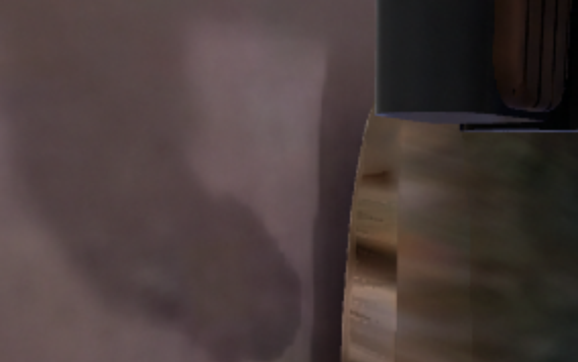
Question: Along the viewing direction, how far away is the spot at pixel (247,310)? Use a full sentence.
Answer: The depth at the spot at pixel (247,310) is 12.1 cm.

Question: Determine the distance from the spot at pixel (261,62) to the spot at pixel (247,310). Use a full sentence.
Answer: Between the spot at pixel (261,62) and the spot at pixel (247,310), the distance is 5.8 cm.

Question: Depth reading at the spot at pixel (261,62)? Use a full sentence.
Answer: Relative to the camera, the spot at pixel (261,62) sits at a depth of 13.1 cm.

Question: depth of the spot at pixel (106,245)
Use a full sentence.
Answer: The distance between the lens and the spot at pixel (106,245) is 11.8 cm.

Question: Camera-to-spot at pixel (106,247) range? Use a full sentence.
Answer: The range from the camera to the spot at pixel (106,247) is 11.8 cm.

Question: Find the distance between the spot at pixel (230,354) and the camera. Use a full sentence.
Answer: Measured from the camera, the spot at pixel (230,354) is 11.8 cm away.

